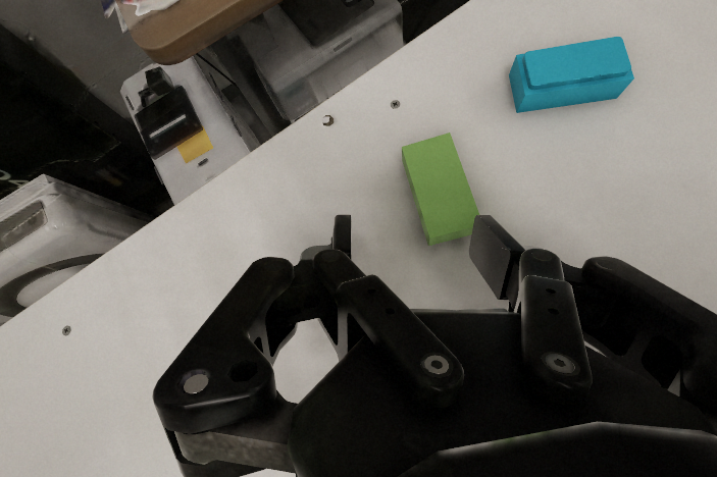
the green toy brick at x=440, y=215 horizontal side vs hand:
right
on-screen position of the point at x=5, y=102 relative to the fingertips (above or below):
above
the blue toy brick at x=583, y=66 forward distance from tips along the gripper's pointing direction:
91 millimetres
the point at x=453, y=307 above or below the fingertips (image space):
below
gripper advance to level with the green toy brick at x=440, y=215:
42 millimetres
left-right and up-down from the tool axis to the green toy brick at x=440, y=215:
26 millimetres to the right; 10 millimetres down
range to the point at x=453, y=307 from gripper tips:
78 millimetres
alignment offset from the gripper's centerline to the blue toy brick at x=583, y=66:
119 millimetres to the right; 69 millimetres up
